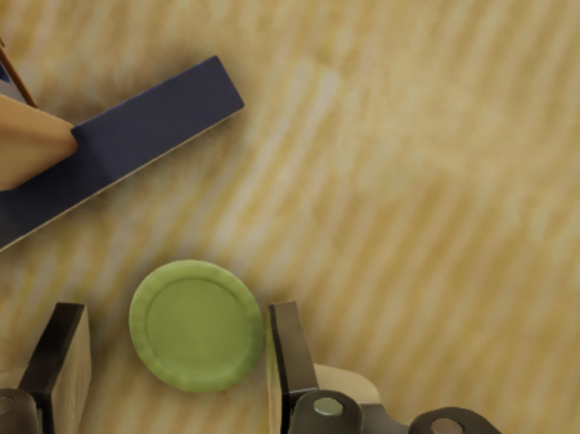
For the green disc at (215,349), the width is 3.4 centimetres.
